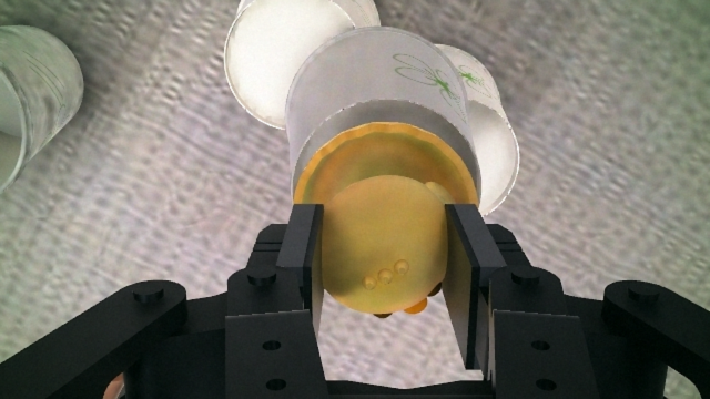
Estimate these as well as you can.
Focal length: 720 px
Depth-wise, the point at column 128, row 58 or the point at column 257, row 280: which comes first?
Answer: point at column 257, row 280
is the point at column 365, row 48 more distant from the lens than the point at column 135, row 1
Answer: nope
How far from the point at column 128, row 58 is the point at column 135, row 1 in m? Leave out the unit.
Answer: 0.027
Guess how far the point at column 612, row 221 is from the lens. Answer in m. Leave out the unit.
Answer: 0.380
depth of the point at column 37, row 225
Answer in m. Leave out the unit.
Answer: 0.379
